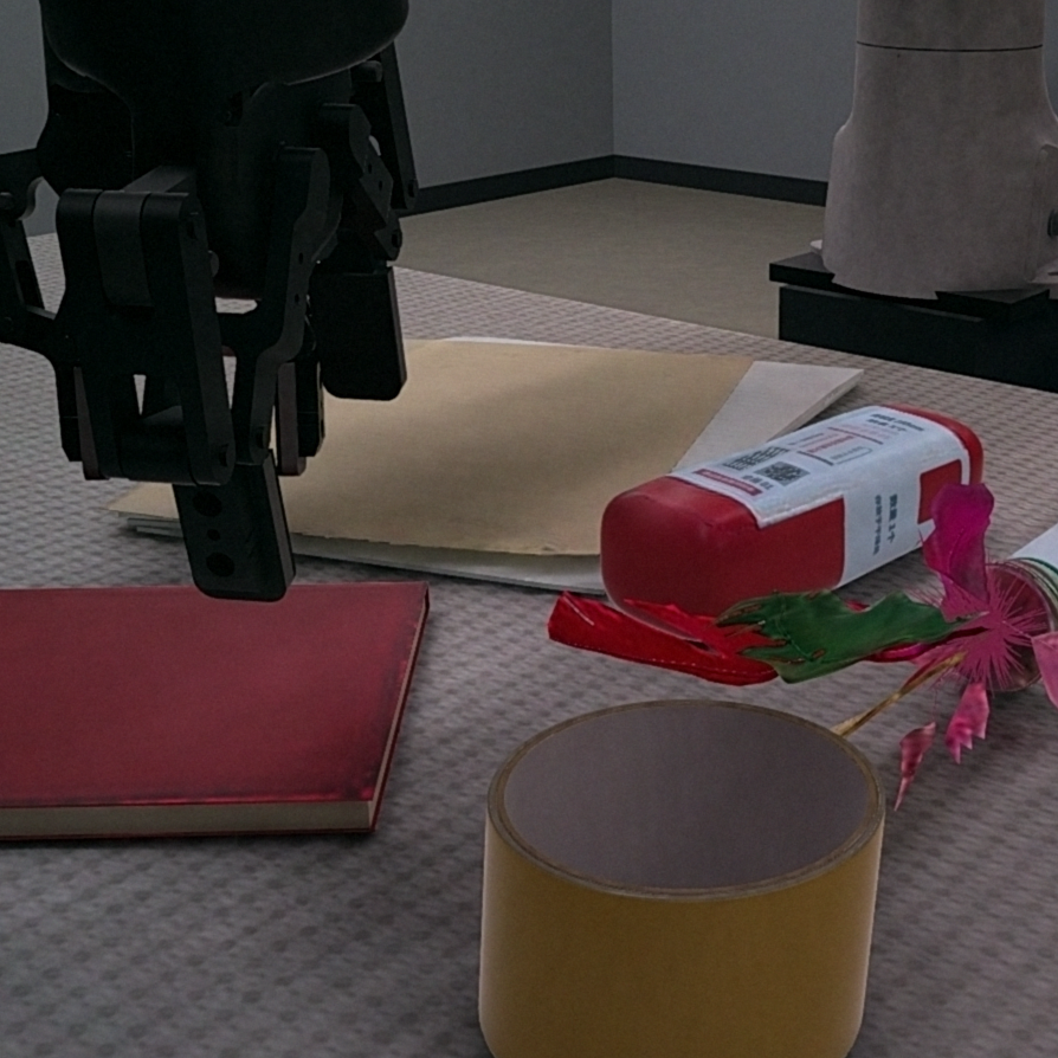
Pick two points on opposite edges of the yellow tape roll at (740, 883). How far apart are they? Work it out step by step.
True size ≈ 8.0 cm
Opposite edges: (482, 895), (875, 895)
Apparent size = 875 - 482 = 393 px
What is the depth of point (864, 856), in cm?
33.8
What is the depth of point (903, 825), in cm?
44.3
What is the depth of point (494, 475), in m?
0.67
